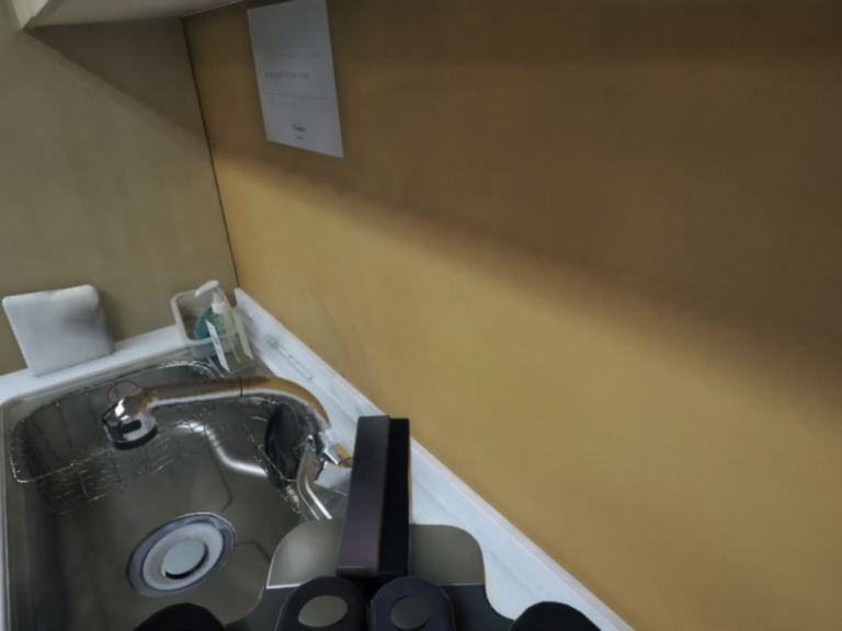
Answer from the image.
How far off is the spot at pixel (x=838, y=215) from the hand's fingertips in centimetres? That's about 34.2cm.
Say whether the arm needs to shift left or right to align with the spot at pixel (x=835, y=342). I'm going with right.
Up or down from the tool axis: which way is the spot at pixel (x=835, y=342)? Go down.
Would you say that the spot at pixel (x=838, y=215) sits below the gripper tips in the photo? No.
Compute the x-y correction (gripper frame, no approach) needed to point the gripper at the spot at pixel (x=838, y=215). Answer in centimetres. It's 25.3cm right and 3.5cm down in the gripper's frame.
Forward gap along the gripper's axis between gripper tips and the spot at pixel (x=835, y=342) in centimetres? About 20.5cm.
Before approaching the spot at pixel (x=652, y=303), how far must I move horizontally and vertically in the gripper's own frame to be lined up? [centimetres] Move 19.5cm right and 14.3cm down.
